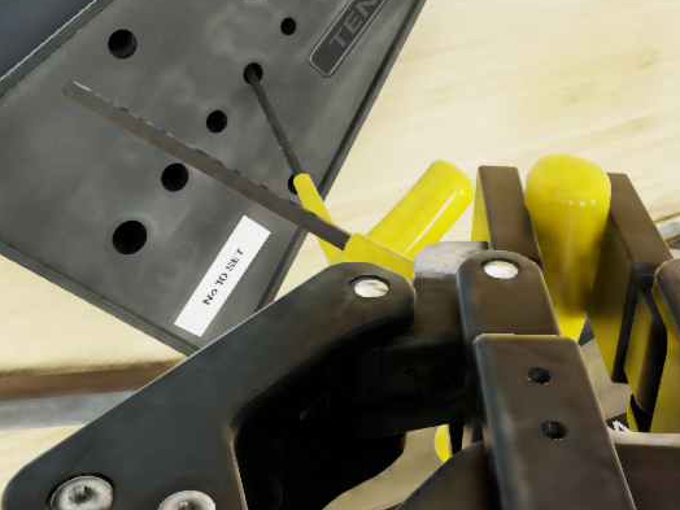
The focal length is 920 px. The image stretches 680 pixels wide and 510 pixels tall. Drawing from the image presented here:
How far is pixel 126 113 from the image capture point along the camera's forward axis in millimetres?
203

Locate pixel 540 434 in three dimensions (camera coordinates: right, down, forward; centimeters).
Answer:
(2.0, 1.7, 9.0)

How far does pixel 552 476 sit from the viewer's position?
0.084 meters

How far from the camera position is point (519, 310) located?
0.117m

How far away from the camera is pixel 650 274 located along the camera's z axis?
0.438 ft

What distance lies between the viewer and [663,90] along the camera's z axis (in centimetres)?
41.5

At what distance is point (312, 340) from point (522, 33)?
28.5cm

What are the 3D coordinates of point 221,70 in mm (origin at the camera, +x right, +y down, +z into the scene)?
(-36, -56, 281)

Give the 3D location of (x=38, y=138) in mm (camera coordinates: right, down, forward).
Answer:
(-83, -32, 259)

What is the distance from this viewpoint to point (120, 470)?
9.1 centimetres

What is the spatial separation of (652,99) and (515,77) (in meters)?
0.081

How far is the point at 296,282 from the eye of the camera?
37.9cm

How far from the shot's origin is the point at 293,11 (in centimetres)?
28.7

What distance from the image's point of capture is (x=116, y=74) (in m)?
0.264
